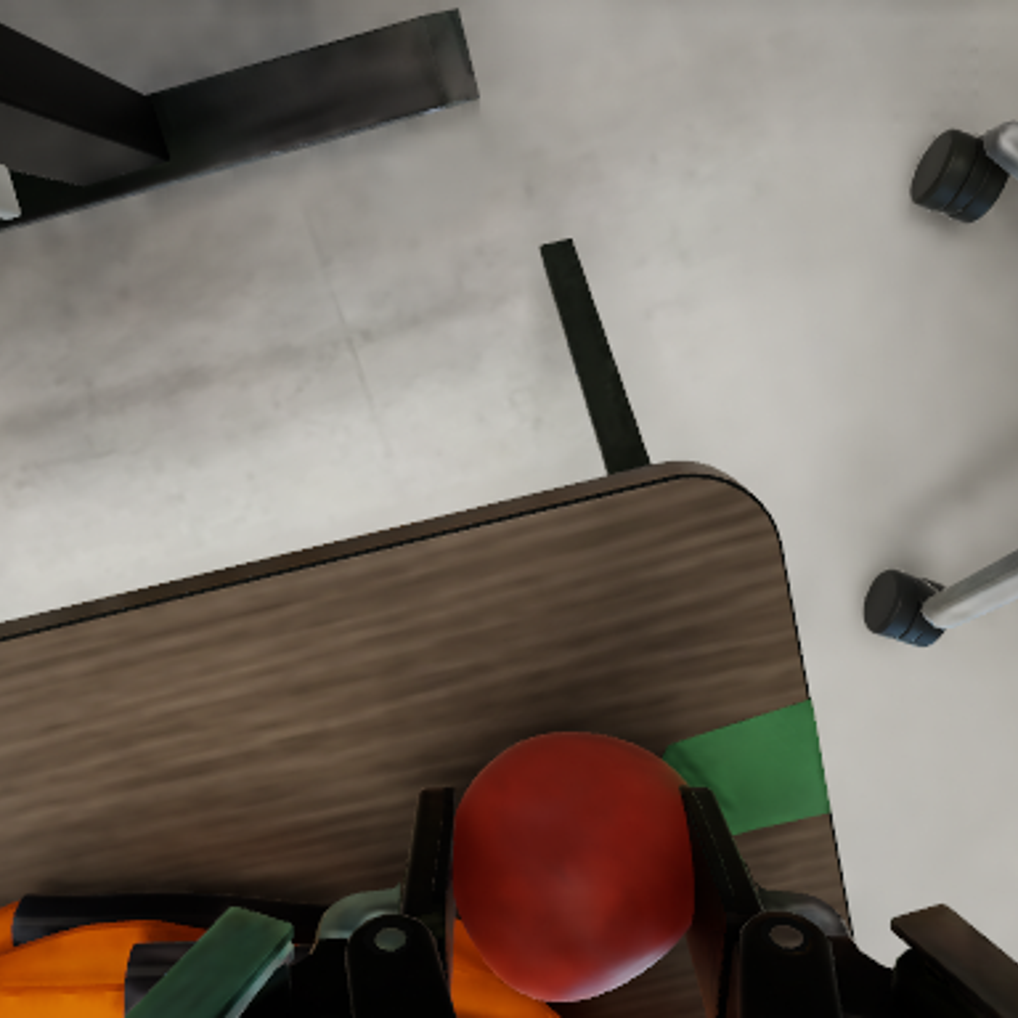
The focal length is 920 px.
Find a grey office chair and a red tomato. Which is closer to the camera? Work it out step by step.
Grey office chair: pixel (963, 194), depth ≈ 74.5 cm
Red tomato: pixel (571, 873), depth ≈ 14.3 cm
Compare the depths: 14.3 < 74.5
Closer to the camera: red tomato
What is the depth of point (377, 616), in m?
0.172
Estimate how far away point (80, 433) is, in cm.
87.2
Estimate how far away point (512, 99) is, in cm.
78.7
